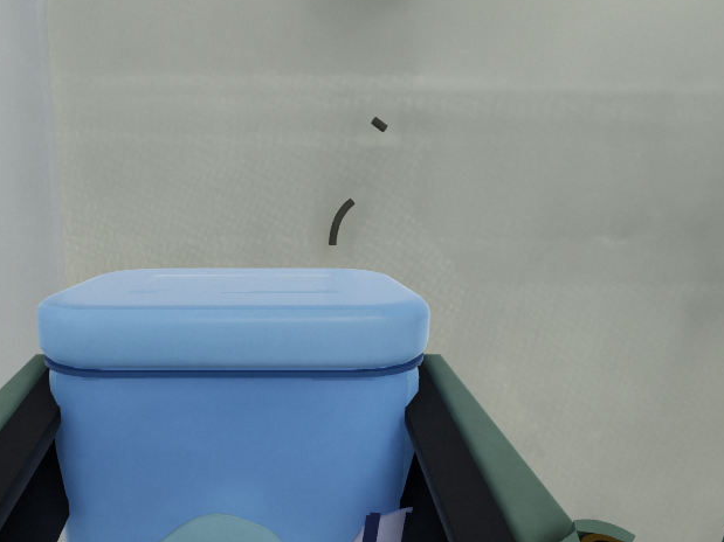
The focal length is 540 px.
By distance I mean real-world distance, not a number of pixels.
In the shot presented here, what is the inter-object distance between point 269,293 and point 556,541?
60 mm

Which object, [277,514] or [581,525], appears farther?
[277,514]

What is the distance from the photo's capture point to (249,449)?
3.53 inches

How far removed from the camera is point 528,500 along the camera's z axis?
3.03 inches

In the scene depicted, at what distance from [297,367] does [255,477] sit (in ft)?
0.071

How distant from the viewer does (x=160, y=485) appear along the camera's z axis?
0.088 meters

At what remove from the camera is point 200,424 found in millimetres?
88

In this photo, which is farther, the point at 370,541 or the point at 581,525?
the point at 370,541

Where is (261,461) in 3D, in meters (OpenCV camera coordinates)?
(-0.018, 0.034, 0.090)

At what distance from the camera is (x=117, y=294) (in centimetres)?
9.5

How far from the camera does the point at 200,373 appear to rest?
0.283ft

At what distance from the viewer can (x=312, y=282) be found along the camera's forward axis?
0.118 meters

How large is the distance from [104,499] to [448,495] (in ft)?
0.195

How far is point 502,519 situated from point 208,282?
0.073 metres

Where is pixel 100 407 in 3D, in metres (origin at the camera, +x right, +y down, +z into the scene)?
(-0.045, 0.024, 0.085)

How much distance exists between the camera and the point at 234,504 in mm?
90

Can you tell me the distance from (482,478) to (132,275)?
0.089m

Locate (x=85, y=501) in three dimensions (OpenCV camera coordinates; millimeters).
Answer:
(-50, 42, 87)

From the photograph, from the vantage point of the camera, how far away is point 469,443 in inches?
3.50
